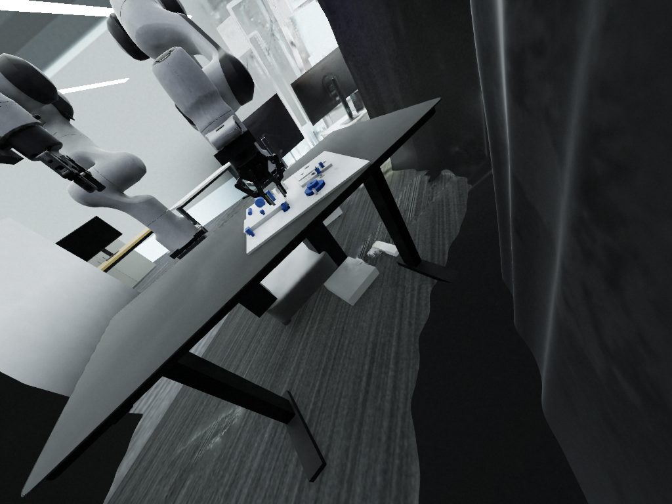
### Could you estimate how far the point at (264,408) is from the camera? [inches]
Approx. 34.4 inches.

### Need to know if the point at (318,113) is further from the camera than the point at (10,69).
Yes.

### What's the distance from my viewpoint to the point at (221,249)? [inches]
Approx. 28.1 inches.

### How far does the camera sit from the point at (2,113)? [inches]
Approx. 18.8 inches.

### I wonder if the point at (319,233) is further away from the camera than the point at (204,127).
Yes.

